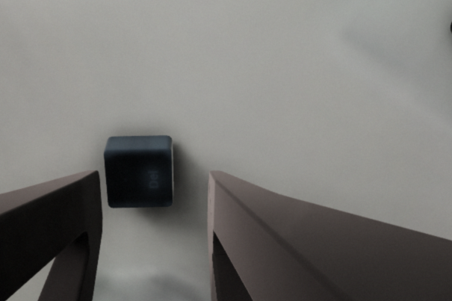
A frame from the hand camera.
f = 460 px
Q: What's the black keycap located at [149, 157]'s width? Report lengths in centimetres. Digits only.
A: 1.6
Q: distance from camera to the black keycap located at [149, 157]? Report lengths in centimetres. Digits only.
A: 10.6
